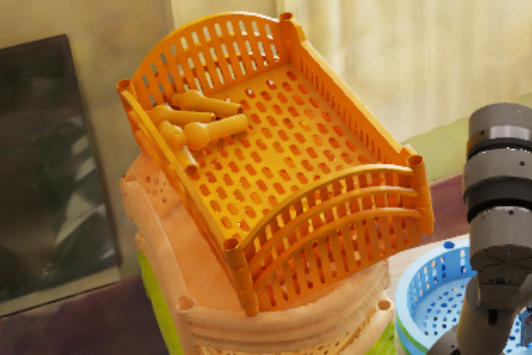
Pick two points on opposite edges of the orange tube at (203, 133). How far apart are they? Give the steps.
Actual span ≈ 11.4 cm
Edge pixels: (174, 143), (245, 119)
Span in the image = √((245 − 174)² + (143 − 119)²) = 75 px
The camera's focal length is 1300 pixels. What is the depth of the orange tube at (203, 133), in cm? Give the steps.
Depth = focal length × actual span / span in the image = 1300 × 11.4 / 75 = 197.6 cm
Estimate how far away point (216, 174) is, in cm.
187.6
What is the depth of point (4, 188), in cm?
258.4
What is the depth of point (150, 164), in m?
2.015
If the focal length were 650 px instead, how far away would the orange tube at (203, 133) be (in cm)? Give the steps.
Depth = focal length × actual span / span in the image = 650 × 11.4 / 75 = 98.8 cm
